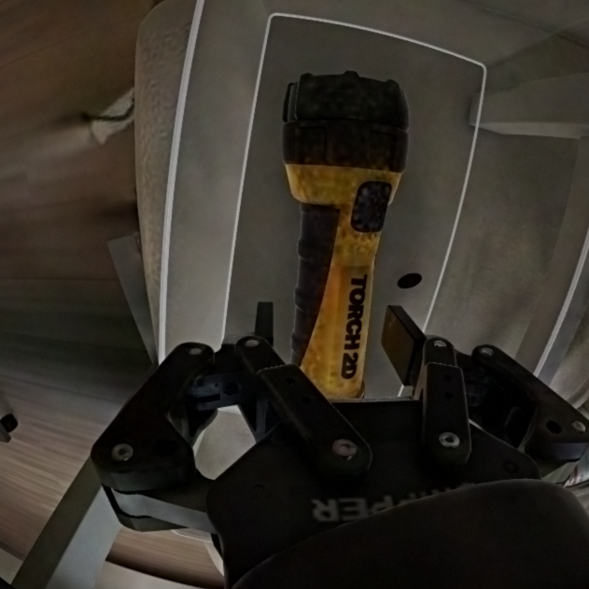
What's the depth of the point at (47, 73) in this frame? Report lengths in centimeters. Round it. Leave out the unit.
56

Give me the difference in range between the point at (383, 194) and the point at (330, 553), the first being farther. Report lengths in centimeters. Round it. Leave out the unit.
12

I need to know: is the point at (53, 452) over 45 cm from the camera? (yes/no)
yes

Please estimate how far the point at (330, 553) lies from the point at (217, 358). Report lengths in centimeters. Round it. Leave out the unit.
9

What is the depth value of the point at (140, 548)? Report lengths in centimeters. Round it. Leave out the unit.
141

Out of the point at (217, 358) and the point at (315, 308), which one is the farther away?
point at (315, 308)

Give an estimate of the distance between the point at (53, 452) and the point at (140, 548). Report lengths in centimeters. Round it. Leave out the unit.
76

